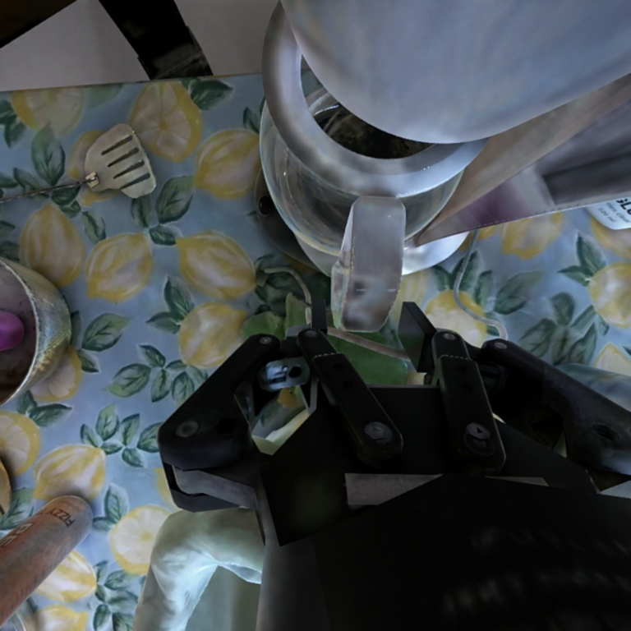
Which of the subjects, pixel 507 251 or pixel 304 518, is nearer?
pixel 304 518

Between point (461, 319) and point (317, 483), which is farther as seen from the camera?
point (461, 319)

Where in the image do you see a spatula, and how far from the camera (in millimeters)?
[94, 161], 309 millimeters

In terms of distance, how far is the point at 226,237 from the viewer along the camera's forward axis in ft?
1.074

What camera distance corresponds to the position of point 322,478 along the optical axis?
0.069m

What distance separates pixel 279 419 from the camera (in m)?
0.337

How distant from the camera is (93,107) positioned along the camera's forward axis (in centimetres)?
32.0

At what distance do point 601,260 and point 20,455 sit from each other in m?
0.677

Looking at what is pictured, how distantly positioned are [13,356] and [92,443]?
0.127 meters

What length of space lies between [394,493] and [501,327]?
21.2cm

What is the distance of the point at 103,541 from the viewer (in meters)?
0.340

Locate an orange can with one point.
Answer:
[38, 555]

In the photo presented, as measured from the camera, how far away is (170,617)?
0.132 metres

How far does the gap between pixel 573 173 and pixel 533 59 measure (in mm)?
84

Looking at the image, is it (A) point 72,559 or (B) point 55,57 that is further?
(B) point 55,57

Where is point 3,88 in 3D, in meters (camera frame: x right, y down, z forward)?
(-1.072, -0.781, 1.040)

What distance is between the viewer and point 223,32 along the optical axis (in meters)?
1.039

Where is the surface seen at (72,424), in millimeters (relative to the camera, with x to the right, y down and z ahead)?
(-269, 120, 335)

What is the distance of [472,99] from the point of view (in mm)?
77
